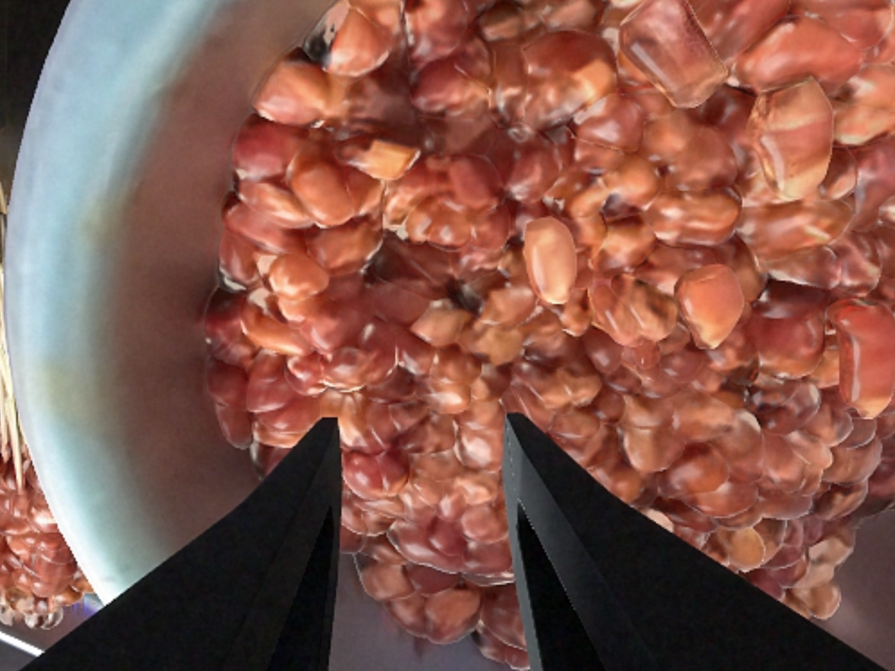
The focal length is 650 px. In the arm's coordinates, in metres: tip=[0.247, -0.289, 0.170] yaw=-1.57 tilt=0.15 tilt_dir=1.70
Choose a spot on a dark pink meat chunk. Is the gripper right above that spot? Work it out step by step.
Dark pink meat chunk: at (673, 29)
Spot straight below the gripper: (467, 176)
Gap right in the picture ≈ 0.060 m
Gap up in the picture ≈ 0.052 m
Picture right, in the arm's axes = (cos(yaw), sin(yaw)) = (cos(-1.57), sin(-1.57)) = (0.001, -1.000)
Picture up, in the arm's axes = (-sin(yaw), cos(yaw)) = (1.000, 0.001)
Move = gap right × picture right + gap up × picture up = 0.060 × (0.001, -1.000) + 0.052 × (1.000, 0.001) = (0.052, -0.060) m
Goal = tip + move = (0.247, -0.289) + (0.052, -0.060) = (0.299, -0.349) m
Distance to move = √(0.052² + (-0.060)²) = 0.079 m
Lined up (within 0.02 m)? 0.079 ≥ 0.02, so no
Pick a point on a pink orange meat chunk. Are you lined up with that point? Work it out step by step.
Pink orange meat chunk: at (800, 155)
Spot straight below the gripper: (467, 176)
Gap right in the picture ≈ 0.104 m
Gap up in the picture ≈ 0.015 m
Picture right, in the arm's axes = (cos(yaw), sin(yaw)) = (cos(-1.57), sin(-1.57)) = (0.001, -1.000)
Picture up, in the arm's axes = (-sin(yaw), cos(yaw)) = (1.000, 0.001)
Move = gap right × picture right + gap up × picture up = 0.104 × (0.001, -1.000) + 0.015 × (1.000, 0.001) = (0.015, -0.104) m
Goal = tip + move = (0.247, -0.289) + (0.015, -0.104) = (0.262, -0.393) m
Distance to move = √(0.015² + (-0.104)²) = 0.105 m
Lined up (within 0.02 m)? 0.105 ≥ 0.02, so no
